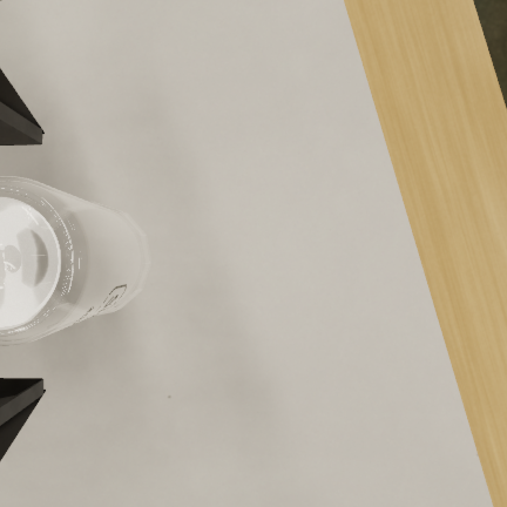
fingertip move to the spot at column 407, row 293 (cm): 21.1 to the right, 2.4 down, 7.6 forward
